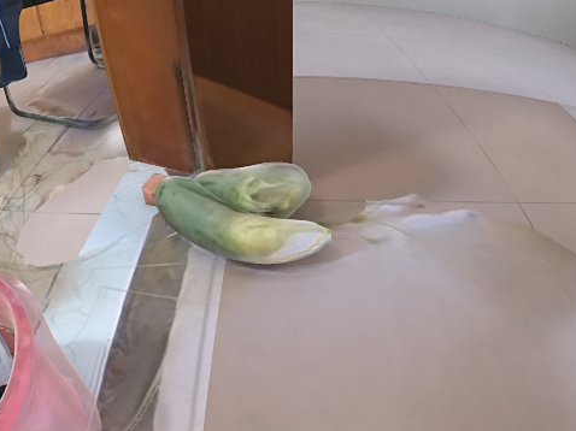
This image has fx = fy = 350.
How far away from the viewer does the green gourds located at (256, 238) sit? Measure in centimetres. Digits only.
Answer: 48.6
I need the actual distance from the marrow located at (265, 193) to the green gourds located at (256, 238), not the on-screen one. Measure in centimetres. Digits only.
Answer: 7.1
If you measured from the camera, would the marrow located at (265, 193) or the surface at (57, 122) be closer?
Answer: marrow located at (265, 193)
Give the depth of the surface at (293, 190) relative to the camera. Measure in centimetres. Digits only.
Answer: 52.1
